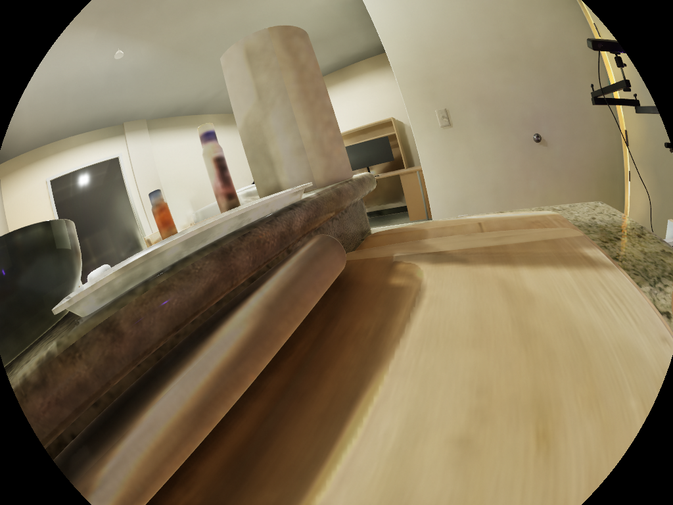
What distance is the orange spice jar at (165, 219) from the camera at?
38.9 cm.
What distance is the paper towel roll at (268, 70) from the camera at?
26.9 cm.
camera to the spot at (542, 126) distance pls
95.2 cm.
How far does the rolling pin at (162, 417) sit from the spot at (333, 124)?
37.8 cm.
